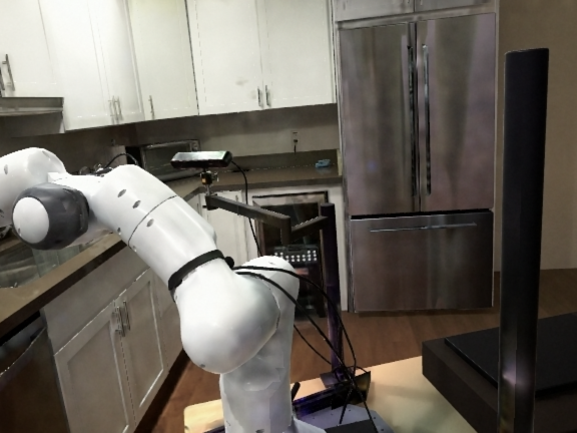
From the viewpoint, the spot at pixel <204, 383> is farther than the spot at pixel <520, 190> by approximately 2.09 m.
Comparing how far the spot at pixel <97, 96> and the spot at pixel <268, 422> are from the camera, the farther is the spot at pixel <97, 96>.
In this image, the depth of the cabinet door at <139, 356> is roughly 2.06 m.
In this image, the depth of the spot at pixel <523, 387> is roughly 0.43 m.
The depth at the spot at pixel <173, 215> is 0.69 m.
Measured from the camera, the spot at pixel <74, 109> is 2.21 m away.
